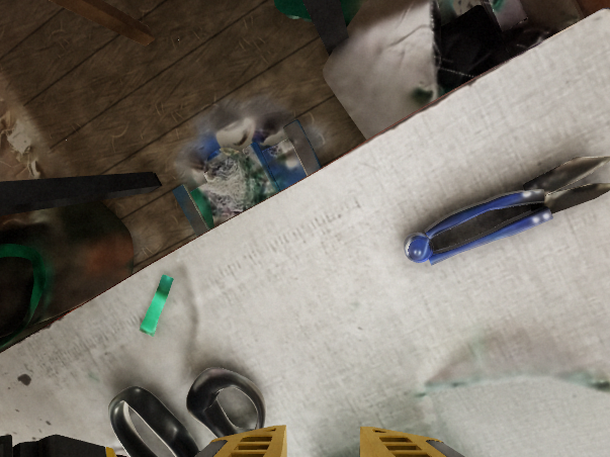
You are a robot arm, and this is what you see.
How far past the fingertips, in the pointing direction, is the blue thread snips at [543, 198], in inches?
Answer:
Roughly 1.6 in.
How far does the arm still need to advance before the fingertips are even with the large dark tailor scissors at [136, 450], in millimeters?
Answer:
104 mm.
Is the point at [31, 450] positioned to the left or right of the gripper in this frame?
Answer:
My answer: left.
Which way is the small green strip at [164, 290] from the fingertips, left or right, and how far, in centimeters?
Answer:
My estimate is 10.1 cm to the left.
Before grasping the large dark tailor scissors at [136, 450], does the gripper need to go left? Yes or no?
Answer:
Yes.
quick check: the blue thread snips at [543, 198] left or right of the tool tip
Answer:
Easy: right.
